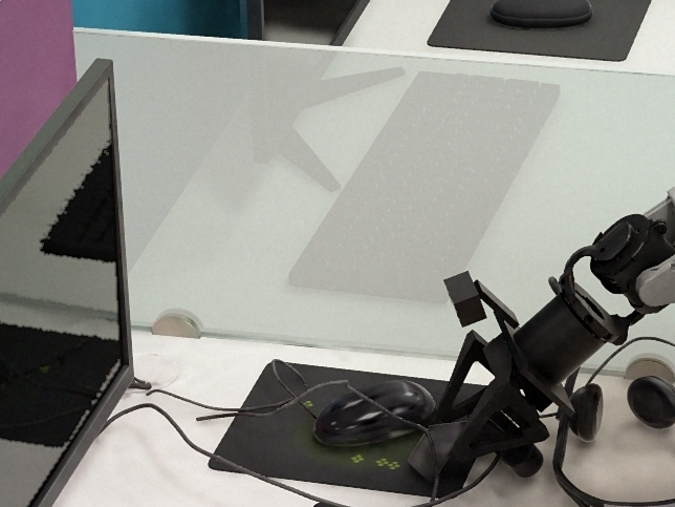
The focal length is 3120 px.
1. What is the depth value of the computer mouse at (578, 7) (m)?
3.40 m.
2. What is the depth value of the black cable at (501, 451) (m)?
2.60 m.
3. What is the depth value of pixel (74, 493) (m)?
2.64 m.
